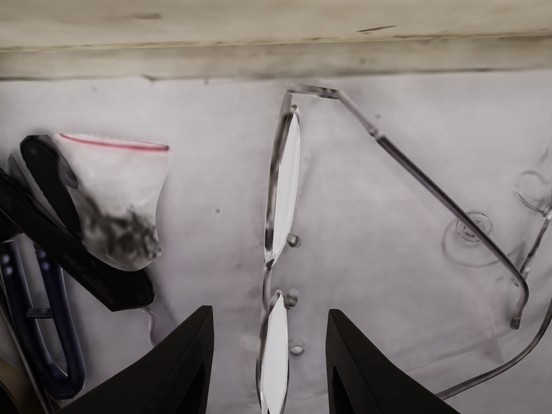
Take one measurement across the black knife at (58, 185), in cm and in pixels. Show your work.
Actual size ≈ 1.4 cm
Endpoints: (43, 195), (74, 175)
Apparent size = √((74 − 43)² + (195 − 175)²) = 37 px
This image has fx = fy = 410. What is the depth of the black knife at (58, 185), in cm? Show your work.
Depth = focal length × actual size ÷ apparent size = 410 × 1.4 ÷ 37 = 15.5 cm
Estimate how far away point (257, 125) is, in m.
0.154
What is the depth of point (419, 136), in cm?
15.5
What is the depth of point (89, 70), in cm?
15.0
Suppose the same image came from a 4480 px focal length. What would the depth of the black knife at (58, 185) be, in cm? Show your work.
Depth = focal length × actual size ÷ apparent size = 4480 × 1.4 ÷ 37 = 169.5 cm
